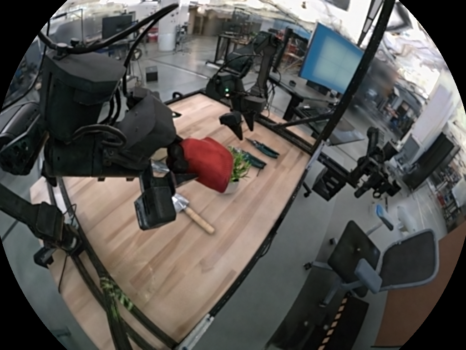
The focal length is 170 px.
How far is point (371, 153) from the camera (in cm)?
52.6
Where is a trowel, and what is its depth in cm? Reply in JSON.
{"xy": [181, 201], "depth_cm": 44.8}
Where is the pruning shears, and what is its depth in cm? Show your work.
Position in the image: (265, 151)
Edge pixels: (245, 137), (278, 157)
Size in the image = √((278 − 245)² + (157 − 137)²) = 39 px
Physical size ≈ 16.0 cm
Distance = focal length × physical size / size in the image = 170 × 16.0 / 39 = 69.7 cm
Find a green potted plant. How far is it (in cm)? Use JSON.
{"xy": [230, 189], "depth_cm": 48.0}
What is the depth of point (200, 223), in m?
0.41
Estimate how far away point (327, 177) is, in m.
0.70
